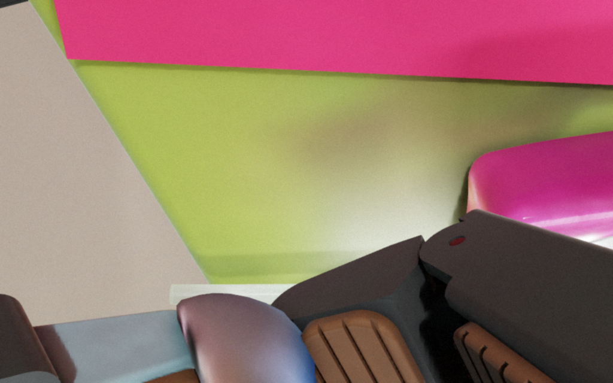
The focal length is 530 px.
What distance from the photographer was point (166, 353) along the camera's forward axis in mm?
72

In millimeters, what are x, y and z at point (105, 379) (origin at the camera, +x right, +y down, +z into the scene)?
(-25, 23, 65)

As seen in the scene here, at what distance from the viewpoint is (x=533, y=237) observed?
0.064 m

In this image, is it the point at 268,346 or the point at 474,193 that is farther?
the point at 474,193

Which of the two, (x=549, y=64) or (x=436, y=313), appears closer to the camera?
(x=436, y=313)

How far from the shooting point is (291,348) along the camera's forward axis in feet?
0.233

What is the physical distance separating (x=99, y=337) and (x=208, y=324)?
0.017m

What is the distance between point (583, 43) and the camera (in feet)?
0.474

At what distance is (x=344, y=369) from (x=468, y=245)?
0.025 metres

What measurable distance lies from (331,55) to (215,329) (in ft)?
0.310

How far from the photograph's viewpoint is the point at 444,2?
134 mm

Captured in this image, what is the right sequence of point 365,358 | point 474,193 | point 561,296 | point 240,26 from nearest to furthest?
point 561,296 → point 365,358 → point 240,26 → point 474,193

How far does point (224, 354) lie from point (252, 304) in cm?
1.1

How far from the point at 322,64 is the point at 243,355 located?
3.82 inches

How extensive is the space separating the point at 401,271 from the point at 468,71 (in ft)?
0.302

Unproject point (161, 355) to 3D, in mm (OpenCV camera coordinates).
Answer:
(-20, 22, 71)

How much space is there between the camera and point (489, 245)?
0.067m

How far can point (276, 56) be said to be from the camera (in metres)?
0.141

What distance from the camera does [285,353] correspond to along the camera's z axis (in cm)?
6.9

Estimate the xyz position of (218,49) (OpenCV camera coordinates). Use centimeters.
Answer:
(-2.3, -3.7, 13.9)

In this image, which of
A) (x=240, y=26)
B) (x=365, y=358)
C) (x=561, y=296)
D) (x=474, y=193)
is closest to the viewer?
(x=561, y=296)

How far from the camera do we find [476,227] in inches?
2.90

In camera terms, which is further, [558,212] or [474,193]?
[474,193]
